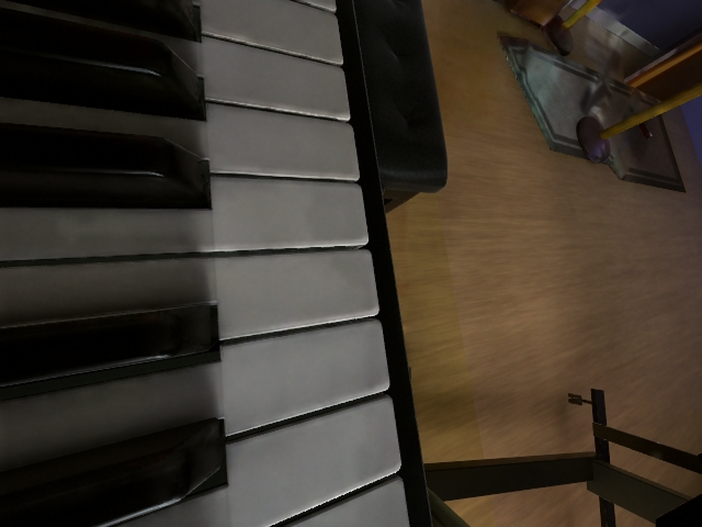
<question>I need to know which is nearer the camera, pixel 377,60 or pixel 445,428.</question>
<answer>Pixel 377,60</answer>
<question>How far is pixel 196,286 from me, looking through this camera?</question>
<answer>Around 6.8 cm</answer>
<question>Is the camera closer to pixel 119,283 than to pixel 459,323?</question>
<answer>Yep</answer>
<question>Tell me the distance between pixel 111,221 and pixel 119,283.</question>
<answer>Around 1.6 cm</answer>
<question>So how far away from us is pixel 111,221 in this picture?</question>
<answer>Around 6.4 cm</answer>
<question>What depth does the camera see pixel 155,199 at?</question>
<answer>Around 7.0 cm</answer>
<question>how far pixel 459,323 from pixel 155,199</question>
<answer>Around 115.4 cm</answer>
